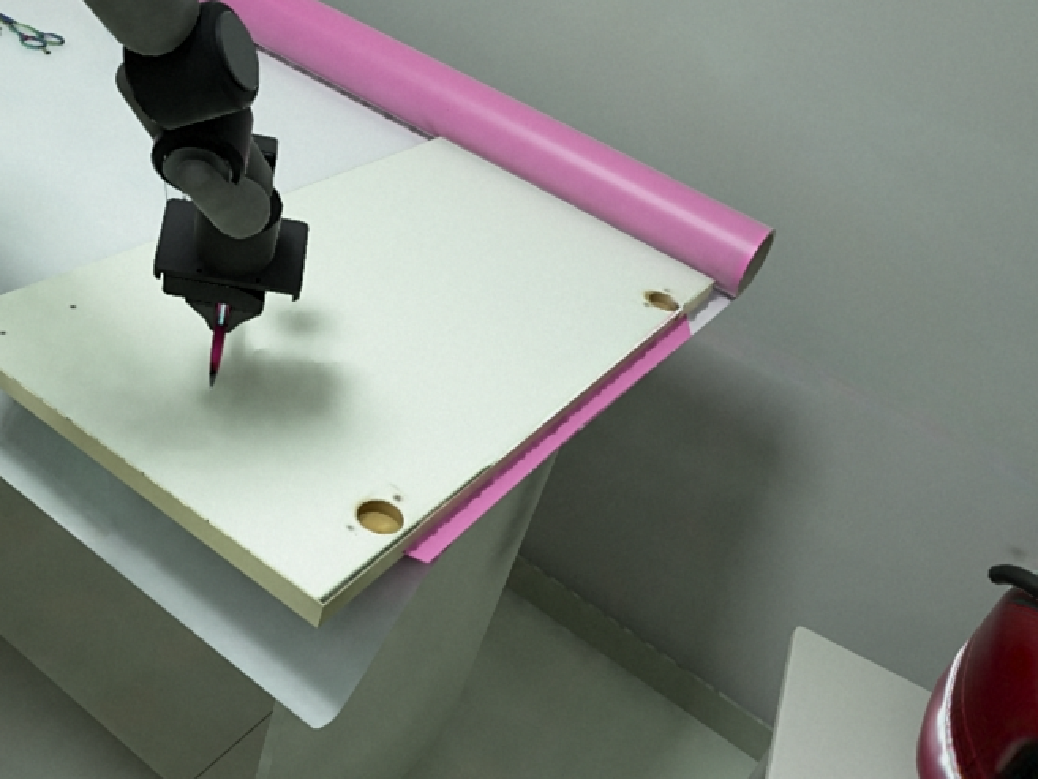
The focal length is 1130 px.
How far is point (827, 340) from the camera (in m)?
1.554
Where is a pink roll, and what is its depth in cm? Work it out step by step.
Position in the image: (597, 176)
Endpoints: (436, 137), (467, 76)
Size in pixels = √((467 - 436)² + (137 - 76)²) = 68 px
Actual size ≈ 8.3 cm
Distance from the camera = focal length × actual size / size in pixels = 1130 × 8.3 / 68 = 137.9 cm
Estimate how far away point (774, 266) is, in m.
1.558
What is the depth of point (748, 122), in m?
1.509
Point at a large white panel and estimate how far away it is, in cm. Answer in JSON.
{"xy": [476, 378], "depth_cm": 97.2}
